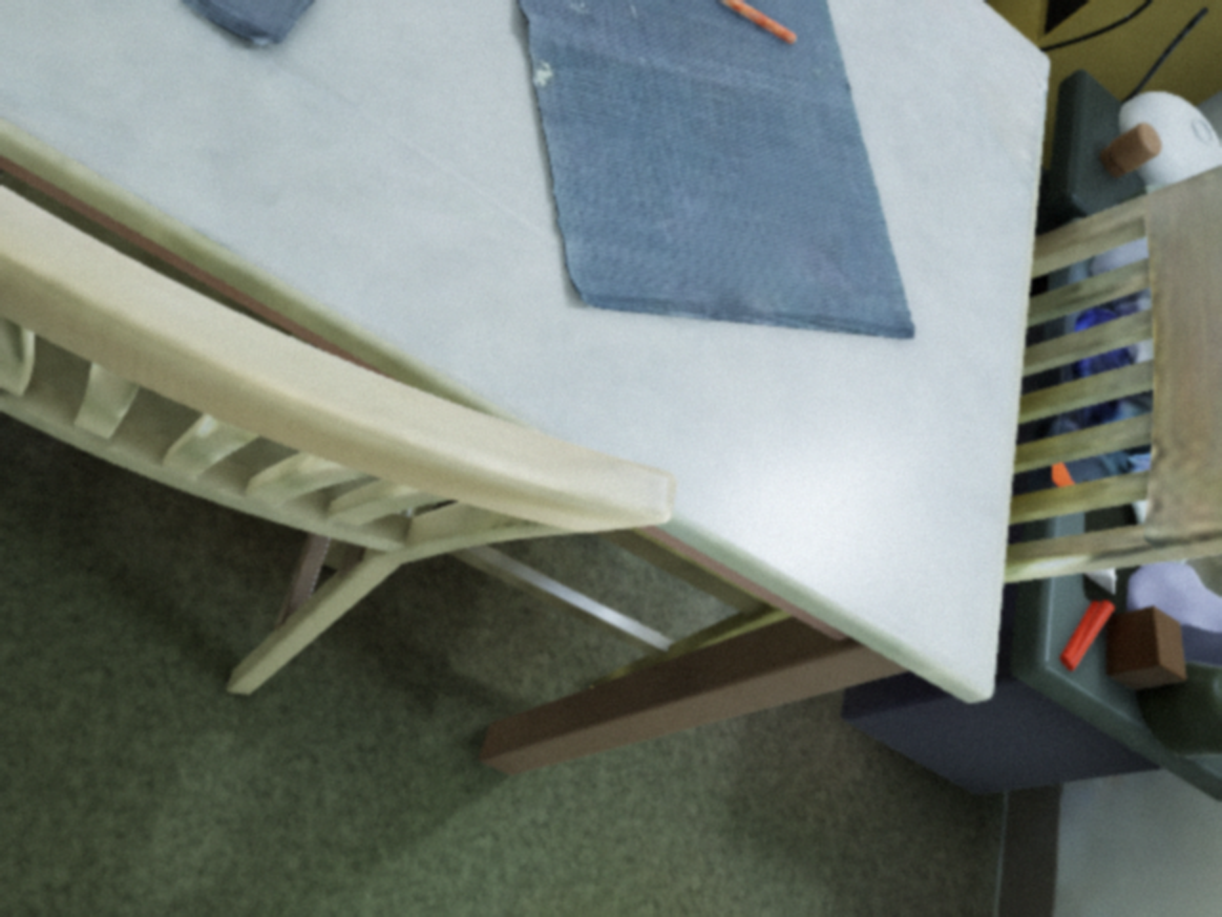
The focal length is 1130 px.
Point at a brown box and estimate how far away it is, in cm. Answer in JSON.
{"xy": [1138, 637], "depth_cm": 138.1}
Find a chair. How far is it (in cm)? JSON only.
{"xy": [1184, 235], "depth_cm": 107.0}
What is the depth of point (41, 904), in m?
1.114
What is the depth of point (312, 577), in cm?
116.4
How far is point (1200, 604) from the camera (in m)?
1.432
